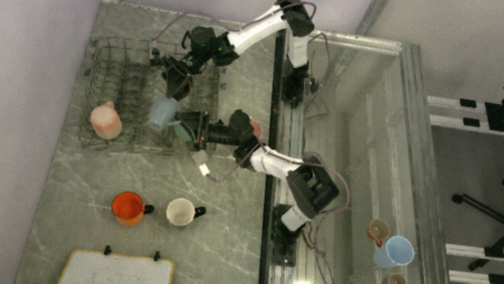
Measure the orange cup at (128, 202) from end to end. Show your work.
Real size ≈ 10.4 cm
Edge pixels: (121, 192), (140, 219)
Size in pixels = √((140 − 121)² + (219 − 192)²) = 33 px
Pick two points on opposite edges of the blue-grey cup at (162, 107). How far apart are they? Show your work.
Real size ≈ 9.1 cm
Edge pixels: (161, 94), (165, 126)
Size in pixels = √((165 − 161)² + (126 − 94)²) = 32 px
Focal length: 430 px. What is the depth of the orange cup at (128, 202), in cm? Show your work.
Depth = focal length × real size / size in pixels = 430 × 10.4 / 33 = 135.5 cm
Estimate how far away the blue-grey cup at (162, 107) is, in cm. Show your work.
Depth = focal length × real size / size in pixels = 430 × 9.1 / 32 = 122.3 cm
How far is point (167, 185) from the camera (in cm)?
142.3
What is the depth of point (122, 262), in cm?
126.0
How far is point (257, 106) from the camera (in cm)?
160.6
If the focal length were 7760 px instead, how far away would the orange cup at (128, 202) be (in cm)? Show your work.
Depth = focal length × real size / size in pixels = 7760 × 10.4 / 33 = 2445.6 cm
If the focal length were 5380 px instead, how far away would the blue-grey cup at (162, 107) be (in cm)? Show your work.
Depth = focal length × real size / size in pixels = 5380 × 9.1 / 32 = 1529.9 cm
